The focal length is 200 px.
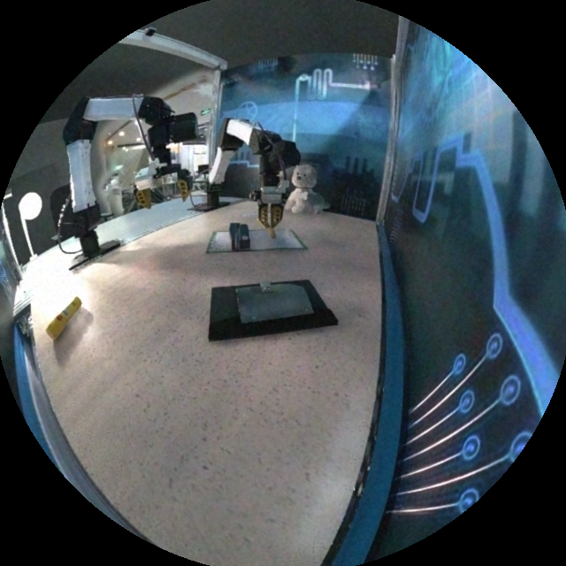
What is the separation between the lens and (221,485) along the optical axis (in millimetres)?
98

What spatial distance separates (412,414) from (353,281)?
269 mm

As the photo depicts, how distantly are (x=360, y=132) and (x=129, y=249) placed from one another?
3.496 feet

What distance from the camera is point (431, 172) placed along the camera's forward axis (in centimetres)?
26.1

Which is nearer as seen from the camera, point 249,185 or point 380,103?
point 380,103

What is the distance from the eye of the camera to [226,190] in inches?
46.51

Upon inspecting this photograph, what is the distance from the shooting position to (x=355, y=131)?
735mm

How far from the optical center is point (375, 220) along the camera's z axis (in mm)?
924

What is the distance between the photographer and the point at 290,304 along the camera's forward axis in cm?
28.2

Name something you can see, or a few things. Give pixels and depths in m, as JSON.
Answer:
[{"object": "white sheet", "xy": [257, 240], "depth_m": 0.526}, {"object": "yellow glue stick", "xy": [71, 305], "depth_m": 0.213}]

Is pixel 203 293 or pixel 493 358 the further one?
pixel 203 293

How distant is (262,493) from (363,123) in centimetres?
118.0

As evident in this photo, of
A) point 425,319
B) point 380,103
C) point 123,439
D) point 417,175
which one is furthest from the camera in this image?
point 380,103

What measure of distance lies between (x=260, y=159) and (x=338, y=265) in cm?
34.4

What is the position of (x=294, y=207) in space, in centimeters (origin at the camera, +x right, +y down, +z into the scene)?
(5.1, -32.3, 81.9)

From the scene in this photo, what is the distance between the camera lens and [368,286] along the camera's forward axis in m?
0.366

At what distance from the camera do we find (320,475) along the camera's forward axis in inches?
4.36

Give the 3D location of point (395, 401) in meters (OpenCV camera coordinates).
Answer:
(0.126, 0.133, 0.173)
